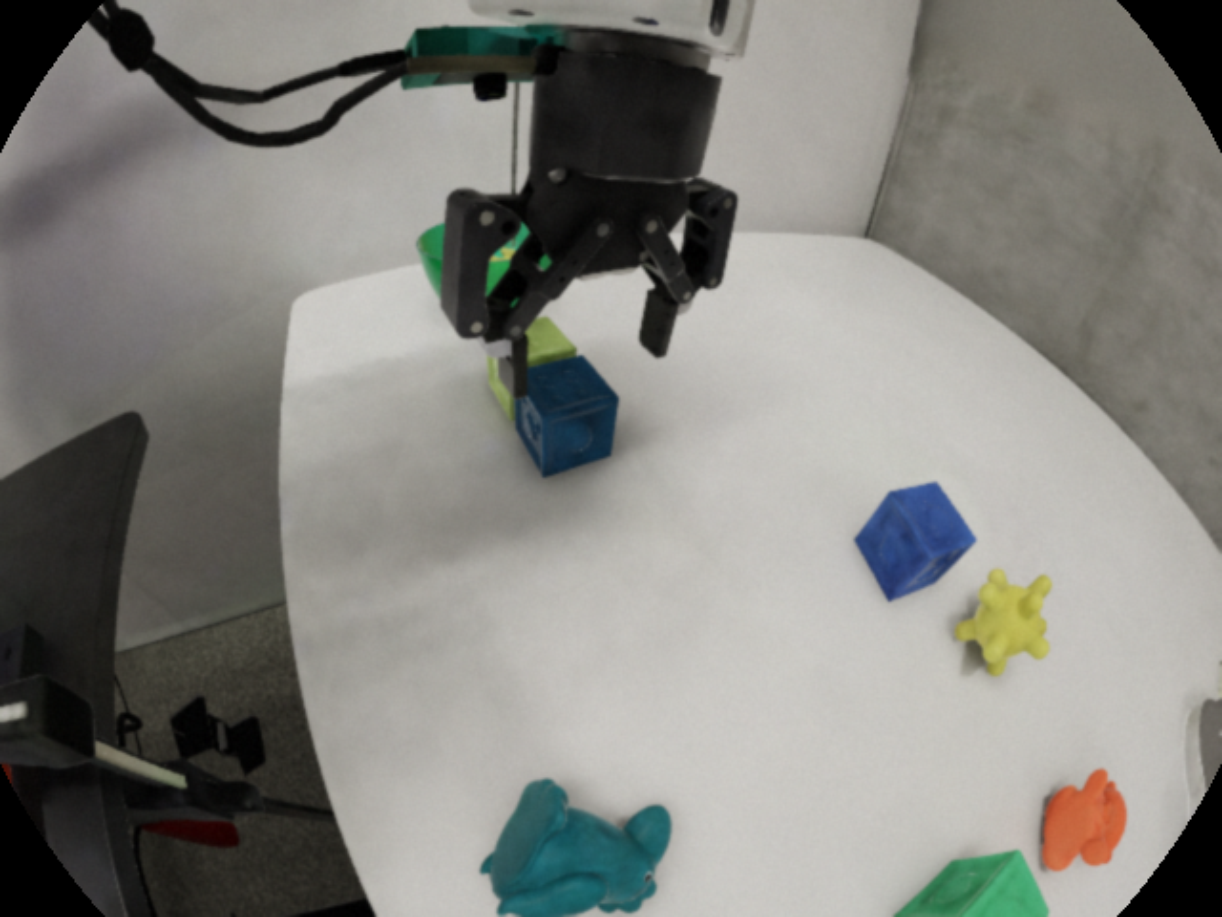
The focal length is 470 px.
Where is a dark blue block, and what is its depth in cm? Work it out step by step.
Location: (562, 394)
Opposite edges: (550, 361), (583, 465)
Size in pixels = √((583 - 550)² + (465 - 361)²) = 109 px
Physical size ≈ 7.6 cm
Distance = focal length × physical size / size in pixels = 470 × 7.6 / 109 = 32.8 cm
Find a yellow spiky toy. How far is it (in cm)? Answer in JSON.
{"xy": [1018, 608], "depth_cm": 20.4}
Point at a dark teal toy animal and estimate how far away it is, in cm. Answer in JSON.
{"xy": [554, 870], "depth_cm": 12.0}
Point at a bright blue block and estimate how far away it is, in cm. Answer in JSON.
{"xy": [913, 558], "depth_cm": 24.7}
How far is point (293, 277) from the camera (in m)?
0.475
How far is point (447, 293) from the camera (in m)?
0.180
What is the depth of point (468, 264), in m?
0.161
